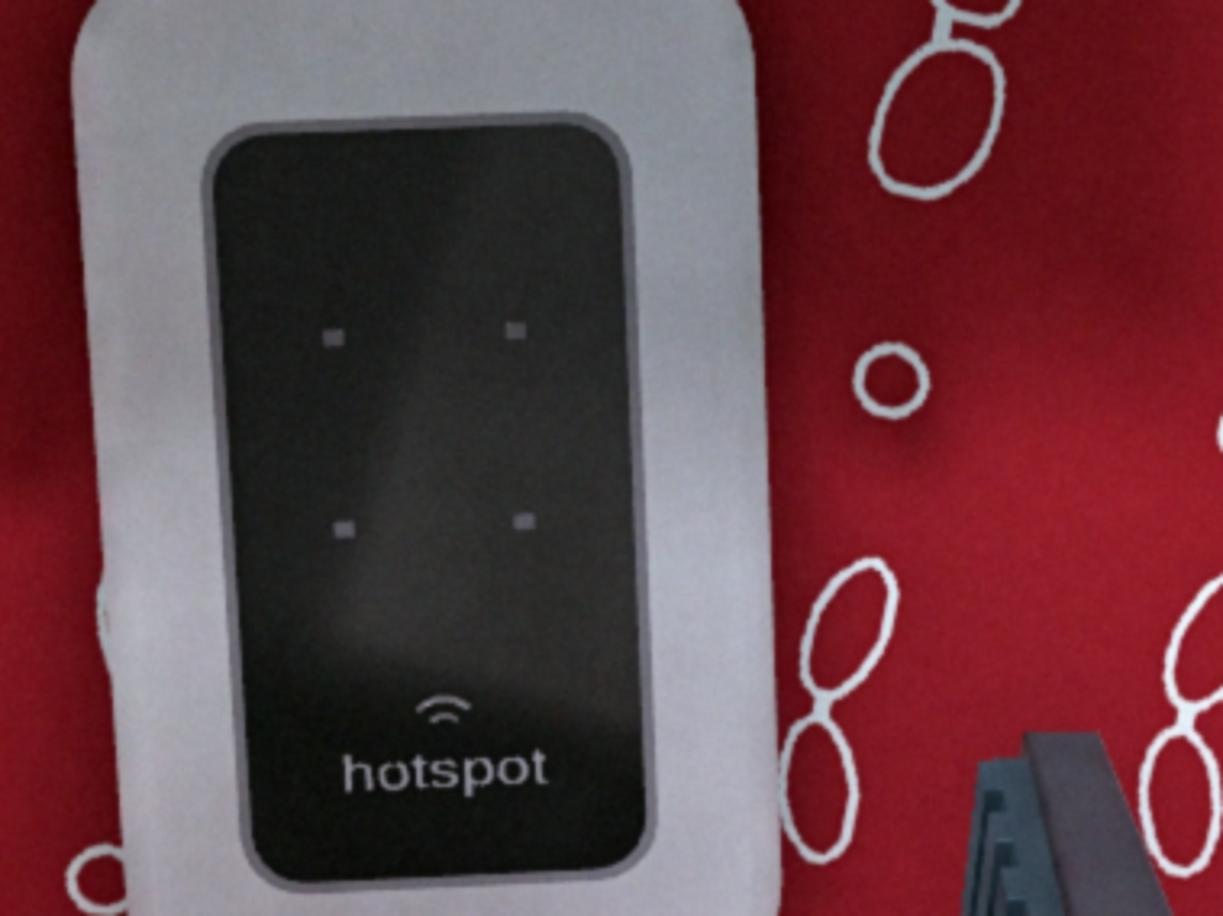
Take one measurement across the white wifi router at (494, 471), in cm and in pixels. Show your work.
Physical size ≈ 5.6 cm
Edge pixels: (96, 485), (767, 463)
Apparent size = √((767 − 96)² + (485 − 463)²) = 671 px
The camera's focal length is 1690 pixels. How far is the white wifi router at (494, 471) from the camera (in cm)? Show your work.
Depth = focal length × physical size ÷ apparent size = 1690 × 5.6 ÷ 671 = 14.1 cm
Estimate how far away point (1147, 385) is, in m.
0.15
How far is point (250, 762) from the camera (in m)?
0.14
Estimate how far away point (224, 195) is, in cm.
13.8
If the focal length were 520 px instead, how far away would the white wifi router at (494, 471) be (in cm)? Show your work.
Depth = focal length × physical size ÷ apparent size = 520 × 5.6 ÷ 671 = 4.3 cm
